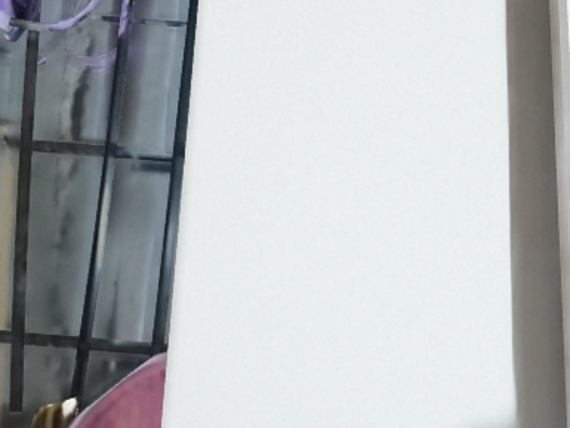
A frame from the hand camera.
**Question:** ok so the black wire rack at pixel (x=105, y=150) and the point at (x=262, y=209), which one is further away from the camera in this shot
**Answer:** black wire rack at pixel (x=105, y=150)

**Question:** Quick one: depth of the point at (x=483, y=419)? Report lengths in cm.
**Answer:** 8.0

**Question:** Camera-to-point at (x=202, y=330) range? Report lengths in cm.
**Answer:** 8.6

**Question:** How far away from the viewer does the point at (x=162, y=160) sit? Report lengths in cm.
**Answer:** 72.1

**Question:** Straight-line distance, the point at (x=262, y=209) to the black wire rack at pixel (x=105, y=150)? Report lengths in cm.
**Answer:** 62.5

